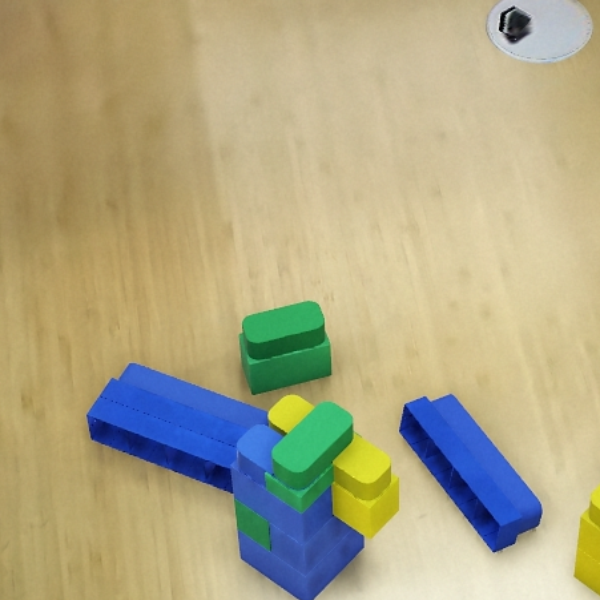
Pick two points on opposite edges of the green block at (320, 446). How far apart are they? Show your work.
True size ≈ 7.3 cm
Edge pixels: (273, 494), (352, 415)
Apparent size = √((352 - 273)² + (494 - 415)²) = 112 px
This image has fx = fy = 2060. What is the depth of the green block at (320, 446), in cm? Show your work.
Depth = focal length × true size / apparent size = 2060 × 7.3 / 112 = 134.3 cm
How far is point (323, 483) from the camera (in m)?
1.35
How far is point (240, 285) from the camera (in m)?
1.62
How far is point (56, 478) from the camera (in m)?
1.50
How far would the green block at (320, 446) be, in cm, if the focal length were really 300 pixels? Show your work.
Depth = focal length × true size / apparent size = 300 × 7.3 / 112 = 19.6 cm
